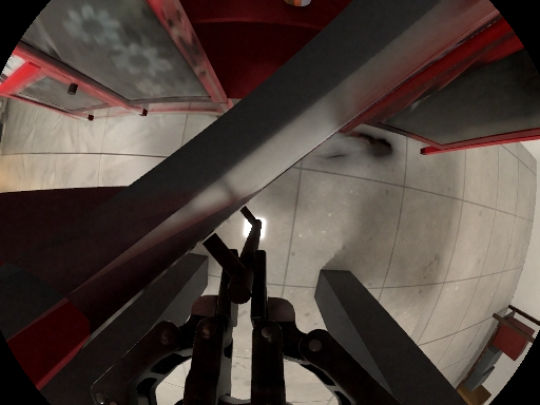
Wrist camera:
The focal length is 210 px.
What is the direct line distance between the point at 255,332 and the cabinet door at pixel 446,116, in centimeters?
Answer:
Approximately 52.2 centimeters.
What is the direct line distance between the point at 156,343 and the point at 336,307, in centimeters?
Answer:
Approximately 50.3 centimeters.
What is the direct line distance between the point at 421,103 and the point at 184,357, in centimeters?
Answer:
Approximately 50.1 centimeters.
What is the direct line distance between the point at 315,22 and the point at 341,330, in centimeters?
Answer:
Approximately 59.0 centimeters.
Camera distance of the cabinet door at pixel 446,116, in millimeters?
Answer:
Approximately 307 millimeters.
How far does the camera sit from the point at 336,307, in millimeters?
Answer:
Approximately 461 millimeters.
